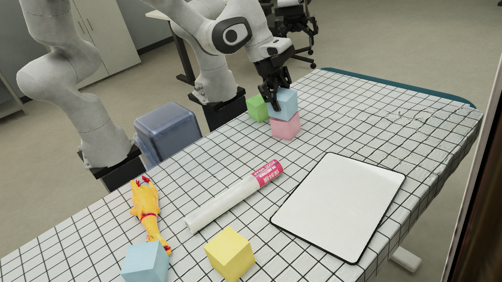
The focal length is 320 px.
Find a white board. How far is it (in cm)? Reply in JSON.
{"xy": [354, 189], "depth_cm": 80.9}
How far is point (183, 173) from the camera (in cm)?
100.8
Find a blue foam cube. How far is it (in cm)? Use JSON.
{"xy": [289, 100], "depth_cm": 96.5}
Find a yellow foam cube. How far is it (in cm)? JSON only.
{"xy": [228, 260], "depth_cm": 63.7}
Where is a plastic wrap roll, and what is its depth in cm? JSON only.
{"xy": [234, 196], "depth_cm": 82.7}
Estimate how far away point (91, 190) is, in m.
2.249
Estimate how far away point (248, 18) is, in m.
0.854
